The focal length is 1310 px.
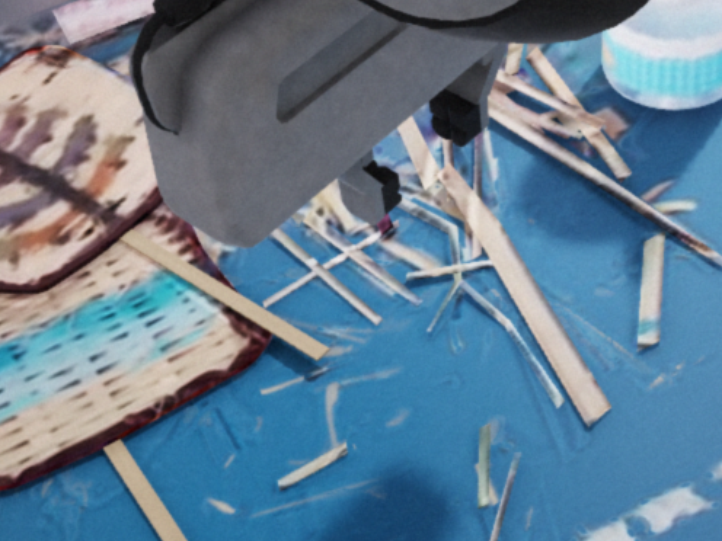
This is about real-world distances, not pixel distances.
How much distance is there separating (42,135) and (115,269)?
0.121 metres

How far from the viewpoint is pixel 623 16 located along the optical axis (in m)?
0.260

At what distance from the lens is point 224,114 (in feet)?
1.251

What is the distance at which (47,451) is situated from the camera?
1.978ft

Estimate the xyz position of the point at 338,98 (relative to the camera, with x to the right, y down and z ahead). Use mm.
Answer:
(-7, -55, 417)

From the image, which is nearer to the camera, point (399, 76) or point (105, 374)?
point (399, 76)

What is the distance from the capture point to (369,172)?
482 millimetres

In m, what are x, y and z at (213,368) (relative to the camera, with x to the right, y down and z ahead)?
(-0.069, 0.046, 0.622)

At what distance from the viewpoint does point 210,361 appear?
625 millimetres

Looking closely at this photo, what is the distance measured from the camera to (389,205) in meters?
0.485

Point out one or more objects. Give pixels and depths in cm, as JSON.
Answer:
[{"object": "long wooden strip", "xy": [577, 378], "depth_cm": 59.2}, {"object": "blue striped woven panel", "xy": [37, 399], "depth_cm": 62.4}, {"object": "leaf pattern woven panel", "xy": [6, 208], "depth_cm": 71.3}]

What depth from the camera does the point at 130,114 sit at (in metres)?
0.754

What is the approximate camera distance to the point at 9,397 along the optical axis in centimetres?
62.7

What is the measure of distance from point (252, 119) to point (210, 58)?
2.4 centimetres

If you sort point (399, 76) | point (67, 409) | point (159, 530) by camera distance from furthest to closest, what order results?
point (67, 409) → point (159, 530) → point (399, 76)

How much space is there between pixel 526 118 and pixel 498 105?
17 millimetres

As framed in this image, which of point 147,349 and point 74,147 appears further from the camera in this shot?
point 74,147

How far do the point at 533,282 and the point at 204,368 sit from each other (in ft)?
0.534
